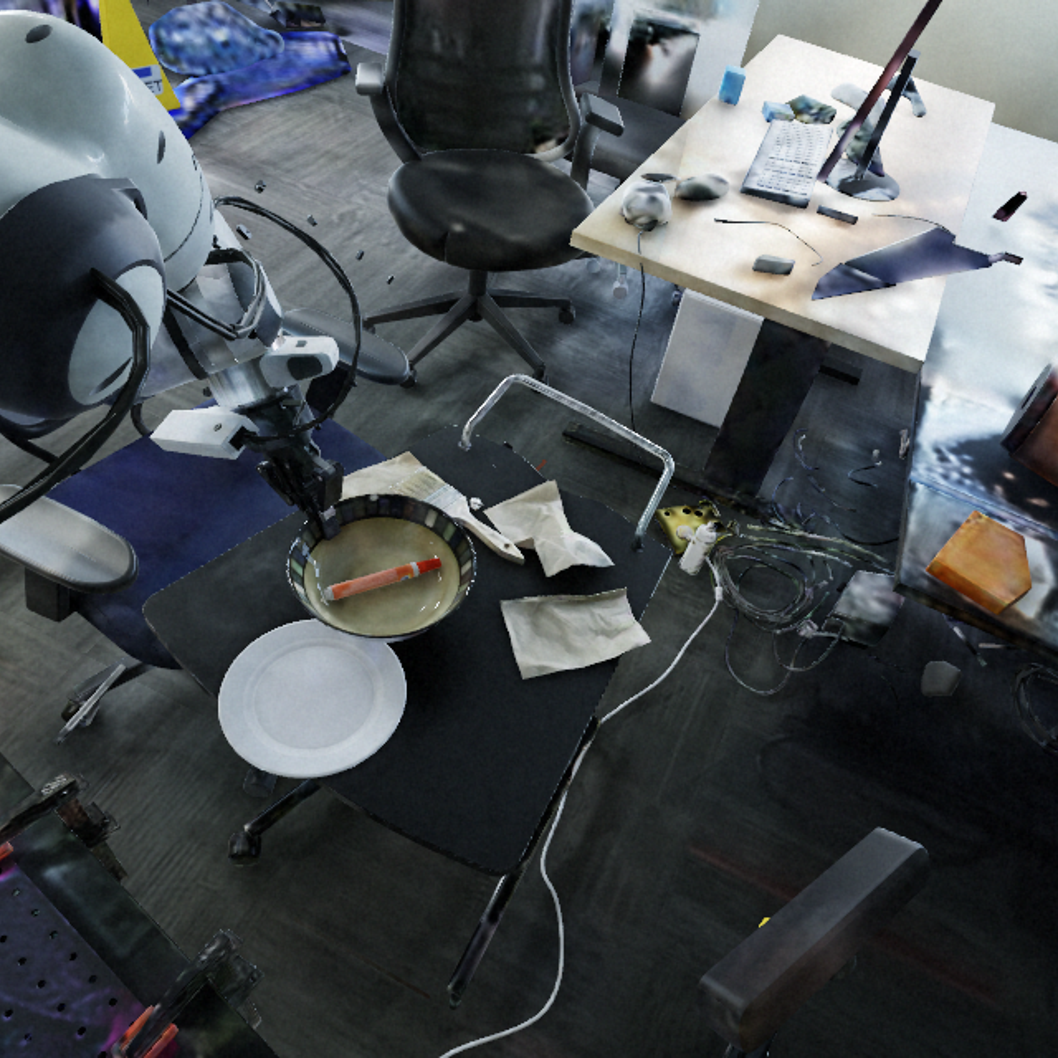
Prompt: The white plate at pixel column 357, row 688 is how far from the camera? In m, please. Tell me briefly.
Response: 0.91 metres, roughly.

Prompt: What depth does the camera see the dark angular slab at? In m, please. Tell me briefly.
Response: 1.63 metres or so.

Prompt: wondering how long the off-white cloth at pixel column 551, row 629 is
In m, please. Tell me briefly.
Response: I'd put the off-white cloth at pixel column 551, row 629 at 0.16 metres.

